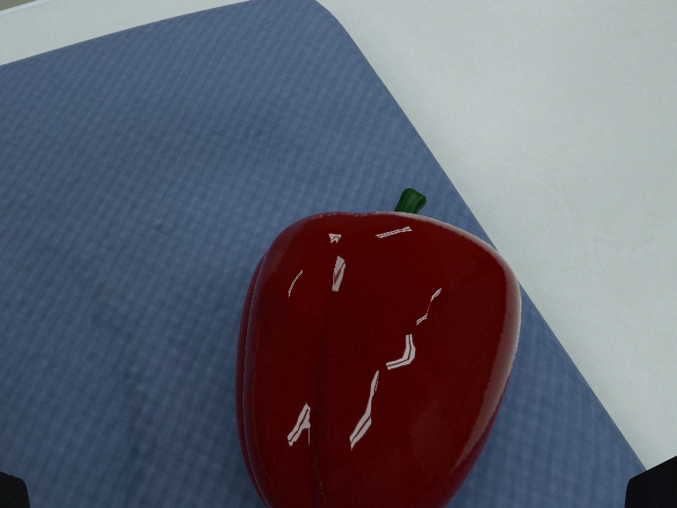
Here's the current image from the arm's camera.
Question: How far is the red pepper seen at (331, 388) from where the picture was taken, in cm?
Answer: 15.4 centimeters

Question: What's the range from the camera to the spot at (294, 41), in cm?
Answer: 32.4 centimeters

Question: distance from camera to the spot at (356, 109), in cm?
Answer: 29.5 centimeters

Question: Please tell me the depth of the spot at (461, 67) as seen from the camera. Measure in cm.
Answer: 37.0 centimeters

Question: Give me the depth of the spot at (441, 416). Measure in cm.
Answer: 15.3 centimeters

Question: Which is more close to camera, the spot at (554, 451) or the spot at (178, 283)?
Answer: the spot at (554, 451)

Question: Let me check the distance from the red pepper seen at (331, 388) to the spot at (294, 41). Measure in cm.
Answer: 21.9 centimeters

